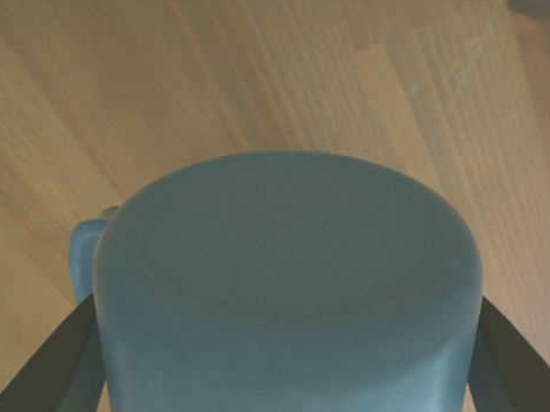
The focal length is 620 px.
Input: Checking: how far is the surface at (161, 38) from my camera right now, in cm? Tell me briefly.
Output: I'd say 18.8 cm.
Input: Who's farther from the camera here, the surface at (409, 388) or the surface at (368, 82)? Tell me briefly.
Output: Probably the surface at (368, 82).
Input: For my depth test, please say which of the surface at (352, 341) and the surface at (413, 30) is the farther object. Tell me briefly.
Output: Probably the surface at (413, 30).
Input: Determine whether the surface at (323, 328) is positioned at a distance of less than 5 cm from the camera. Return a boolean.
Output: False
